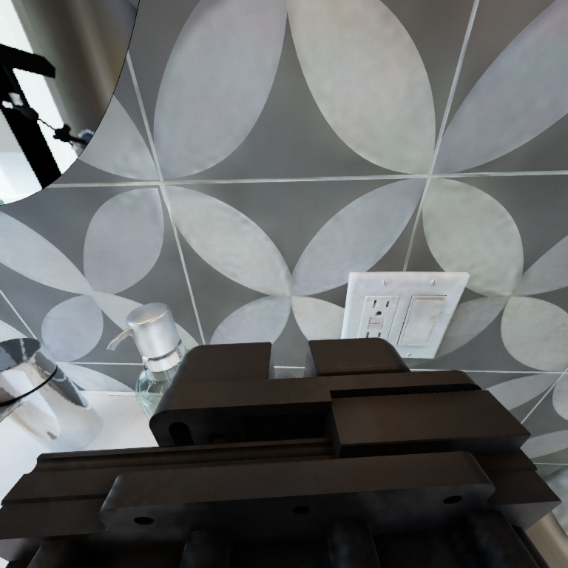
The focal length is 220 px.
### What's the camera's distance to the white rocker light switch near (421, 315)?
22.5 centimetres

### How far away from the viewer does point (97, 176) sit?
18.6 centimetres

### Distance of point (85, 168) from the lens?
18.3 centimetres

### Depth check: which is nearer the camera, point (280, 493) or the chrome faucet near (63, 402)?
Point (280, 493)

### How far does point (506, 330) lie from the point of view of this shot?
24.2 centimetres

